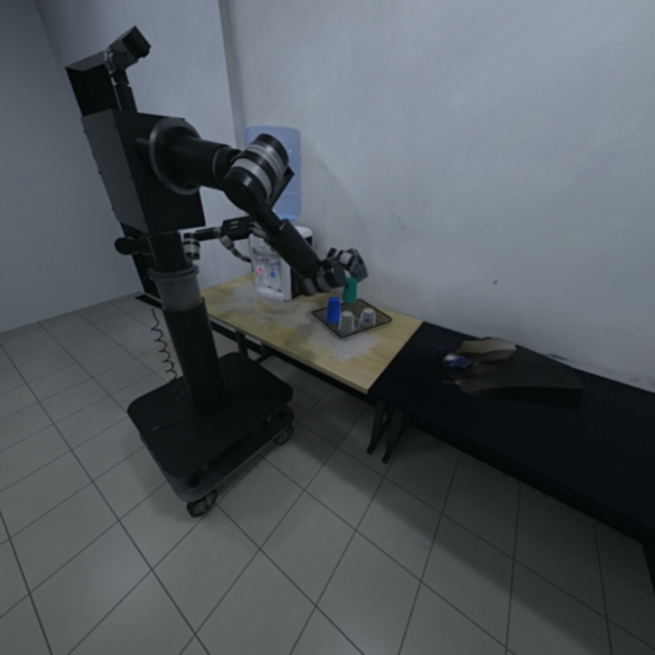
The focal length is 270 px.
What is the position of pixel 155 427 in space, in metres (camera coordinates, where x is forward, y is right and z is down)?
(1.182, -0.754, 0.440)

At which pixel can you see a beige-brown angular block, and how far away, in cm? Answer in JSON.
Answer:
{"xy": [482, 350], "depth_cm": 99.3}

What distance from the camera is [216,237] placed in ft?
3.902

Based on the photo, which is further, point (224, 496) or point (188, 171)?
point (224, 496)

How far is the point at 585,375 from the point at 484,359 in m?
0.419

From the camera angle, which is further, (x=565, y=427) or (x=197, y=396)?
(x=197, y=396)

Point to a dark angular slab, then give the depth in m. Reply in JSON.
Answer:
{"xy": [530, 386], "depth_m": 0.890}

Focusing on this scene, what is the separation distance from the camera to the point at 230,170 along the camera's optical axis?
0.605m

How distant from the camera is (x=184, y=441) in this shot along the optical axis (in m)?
1.132

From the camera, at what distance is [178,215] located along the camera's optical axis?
79.9 cm

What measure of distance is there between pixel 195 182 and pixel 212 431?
0.977 metres

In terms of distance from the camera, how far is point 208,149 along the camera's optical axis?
0.612m

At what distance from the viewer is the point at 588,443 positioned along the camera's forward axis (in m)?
0.785

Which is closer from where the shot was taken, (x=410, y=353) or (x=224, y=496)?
(x=410, y=353)

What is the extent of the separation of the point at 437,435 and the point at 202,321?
145.2cm

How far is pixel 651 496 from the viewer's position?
0.659 m

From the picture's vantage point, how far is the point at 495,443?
2.548 feet

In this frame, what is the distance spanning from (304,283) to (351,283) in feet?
1.757

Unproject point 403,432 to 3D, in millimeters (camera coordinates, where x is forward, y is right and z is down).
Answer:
(1653, 469, 647)
